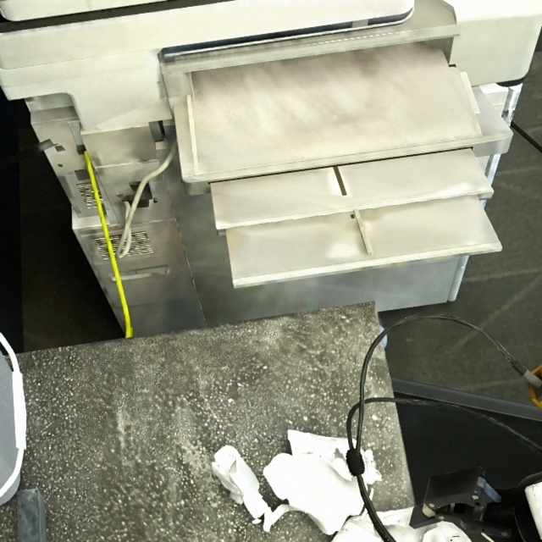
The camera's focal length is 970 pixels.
1. Distance from camera: which is greater, point (353, 0) or the white crumpled paper seen at (318, 480)? Use a full sentence.
Between point (353, 0) and the white crumpled paper seen at (318, 480), the one lying at greater depth is point (353, 0).
2. Distance from camera: which is greater, point (52, 292) or the heavy duty stapler seen at (30, 515)? Use a full sentence.
Between point (52, 292) and the heavy duty stapler seen at (30, 515), the one lying at greater depth is point (52, 292).
3. Distance from camera: which is greater, point (405, 32) or point (71, 500)? Use a full sentence.
Between point (405, 32) and point (71, 500), the one lying at greater depth is point (405, 32).
4. Distance from camera: which is greater, point (58, 359) or point (61, 168)? Use a full sentence.
Between point (58, 359) and point (61, 168), the one lying at greater depth is point (61, 168).
5. Roughly how far is the heavy duty stapler seen at (30, 515) from the white crumpled paper seen at (318, 480) in the actual scene? [m] A rough figure will do. Use a full sentence.
The direct distance between the heavy duty stapler seen at (30, 515) and the white crumpled paper seen at (318, 480) works out to 0.28 meters.
6. Give me the range from the camera to point (216, 480). [m] A rough figure will do. Tell me briefly.
The camera is separated from point (216, 480) by 1.01 meters.
7. Roughly how far is point (216, 480) from point (71, 500) in the actual scene? [m] A rough figure will do. Tell me briefly.
The estimated distance from point (71, 500) to point (216, 480) is 0.15 meters.
